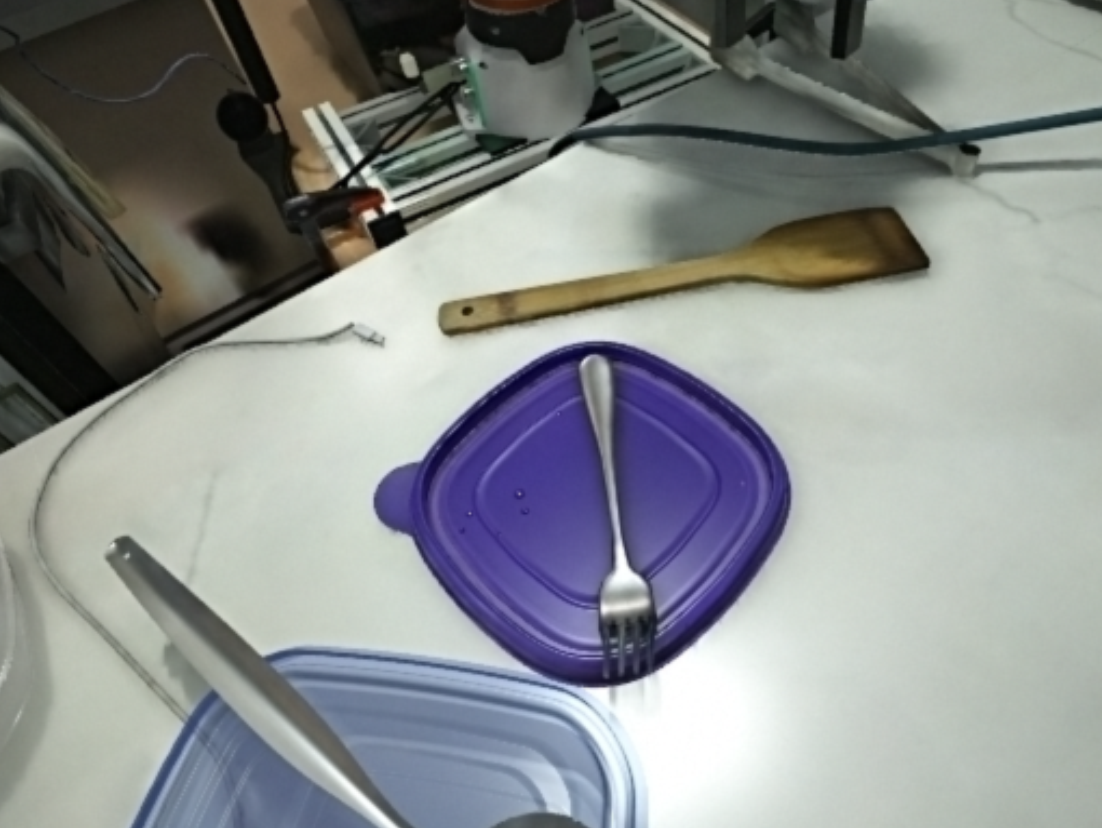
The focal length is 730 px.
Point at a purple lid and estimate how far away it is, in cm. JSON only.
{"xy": [521, 446], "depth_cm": 39.3}
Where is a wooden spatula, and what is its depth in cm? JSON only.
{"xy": [828, 245], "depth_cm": 45.5}
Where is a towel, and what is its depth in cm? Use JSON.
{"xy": [20, 154], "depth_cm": 92.8}
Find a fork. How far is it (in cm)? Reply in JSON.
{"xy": [597, 377], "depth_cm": 40.8}
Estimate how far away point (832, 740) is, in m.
0.288
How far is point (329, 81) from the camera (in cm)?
107.4
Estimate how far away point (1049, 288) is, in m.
0.420
